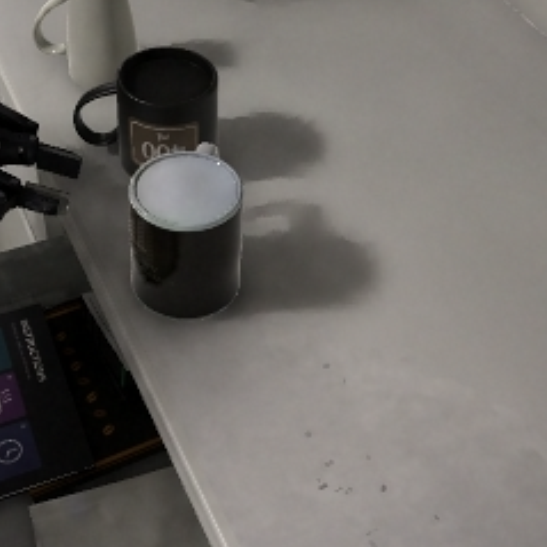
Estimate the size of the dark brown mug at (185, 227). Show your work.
Physical size: about 13.0 cm
Endpoints: (185, 151), (185, 320)
Size in the image = 320 - 151 = 169 px
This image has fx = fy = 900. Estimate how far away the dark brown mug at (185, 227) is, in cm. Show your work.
Distance = focal length * physical size / size in the image = 900 * 13.0 / 169 = 69.2 cm
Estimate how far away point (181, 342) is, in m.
0.693
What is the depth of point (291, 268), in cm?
75.1
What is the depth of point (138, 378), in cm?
69.1
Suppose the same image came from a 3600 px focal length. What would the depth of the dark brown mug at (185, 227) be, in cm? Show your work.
Distance = focal length * physical size / size in the image = 3600 * 13.0 / 169 = 276.9 cm
